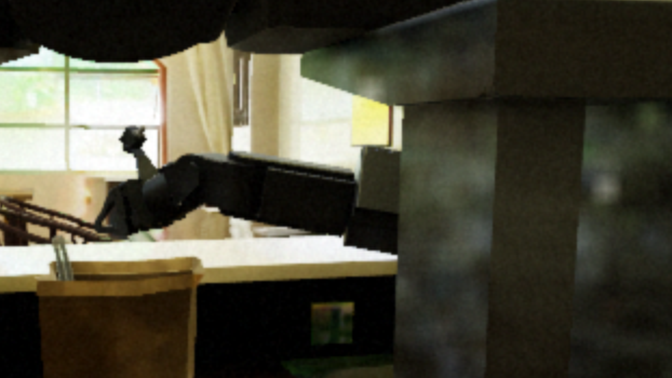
(1) Can you see whether the spot at (x=580, y=150) or the brown paper bag located at (x=109, y=366) is farther from the camera?
Solution: The brown paper bag located at (x=109, y=366).
(2) which one is more distant the spot at (x=392, y=91) or the spot at (x=370, y=152)
Solution: The spot at (x=370, y=152).
(3) Checking: how far is the spot at (x=217, y=31) from my camera right now?
Solution: 38.1 centimeters.
(4) Please give distance of the brown paper bag located at (x=109, y=366) from the spot at (x=217, y=31).
Solution: 62.5 centimeters.
(5) Say the depth of the spot at (x=269, y=322).
Solution: 132.7 centimeters.
(6) Checking: how far is the spot at (x=264, y=299) from my camera right now?
Solution: 131.9 centimeters.
